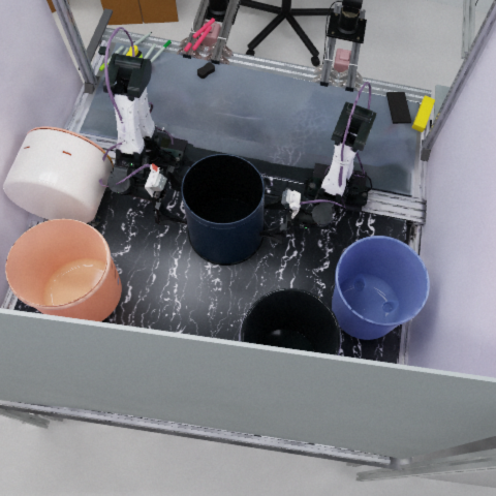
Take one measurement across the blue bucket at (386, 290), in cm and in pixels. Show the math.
Physical span ≈ 25.0 cm
Edge pixels: (355, 242), (397, 326)
Span in the image = sqrt((397 - 355)^2 + (326 - 242)^2) = 94 px
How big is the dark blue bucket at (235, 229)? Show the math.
Physical span ≈ 33.6 cm
Edge pixels: (222, 154), (222, 265)
Span in the image = 265 - 154 = 111 px
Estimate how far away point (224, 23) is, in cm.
200.4
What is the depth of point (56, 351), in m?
0.738
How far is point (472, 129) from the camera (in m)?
1.439
